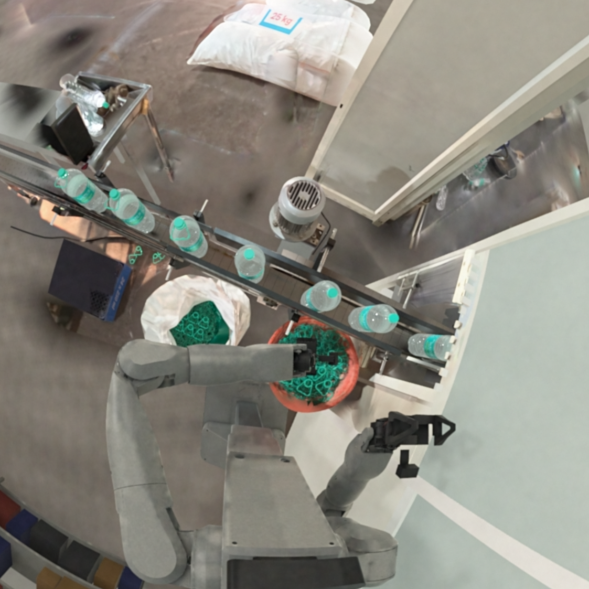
Query: Depth order question: does the white open sack at pixel (170, 313) come after the dark navy box at pixel (83, 280) going away from the camera?
Result: no
Query: Depth order question: does pixel (352, 444) come after the grey motor at pixel (308, 205) going away from the camera?
Result: no
Query: Depth order question: does the water bottle at pixel (129, 205) come after the red container at pixel (298, 404) going away from the camera?
Result: no
Query: Depth order question: does pixel (422, 102) come after pixel (90, 270) going away from the camera?
Result: no
Query: Depth order question: does pixel (266, 249) come after pixel (201, 532) going away from the camera?
Result: yes
Query: Depth order question: does pixel (387, 45) come after pixel (491, 60) going away from the camera?
Result: yes
Query: Please give distance of the grey motor at pixel (308, 205) from the white open sack at pixel (170, 313). Measure in cm. Digits only.
Result: 93.5
